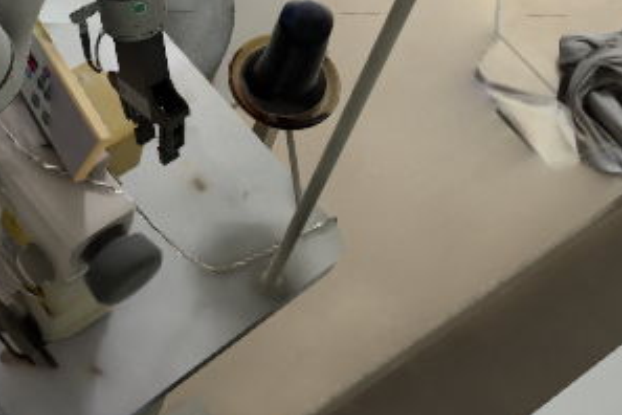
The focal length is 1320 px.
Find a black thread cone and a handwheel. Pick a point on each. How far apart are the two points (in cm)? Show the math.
Black thread cone: pixel (294, 70), depth ~ 137.6 cm
Handwheel: pixel (124, 252), depth ~ 126.8 cm
Gap in the image plane ~ 25.3 cm
Depth gap = 137.6 - 126.8 = 10.8 cm
Total distance = sqrt(gap in the image plane**2 + depth gap**2) = sqrt(25.3**2 + 10.8**2) = 27.5 cm
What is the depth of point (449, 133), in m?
2.66
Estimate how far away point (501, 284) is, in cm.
242.7
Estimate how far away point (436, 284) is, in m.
2.49
